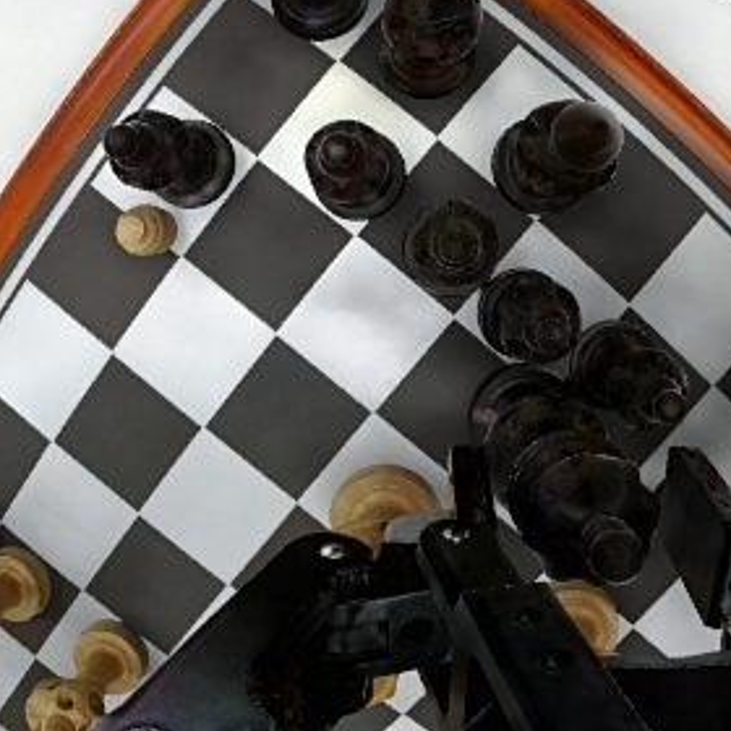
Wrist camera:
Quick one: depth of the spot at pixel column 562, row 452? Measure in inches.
About 6.2 inches
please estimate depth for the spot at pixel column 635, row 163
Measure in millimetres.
About 232 millimetres
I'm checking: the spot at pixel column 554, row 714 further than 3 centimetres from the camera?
Yes
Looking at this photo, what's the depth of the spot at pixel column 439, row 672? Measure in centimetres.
About 11.7 centimetres
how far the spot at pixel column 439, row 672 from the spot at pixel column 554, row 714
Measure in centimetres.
About 4.5 centimetres
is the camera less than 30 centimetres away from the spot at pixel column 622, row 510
Yes
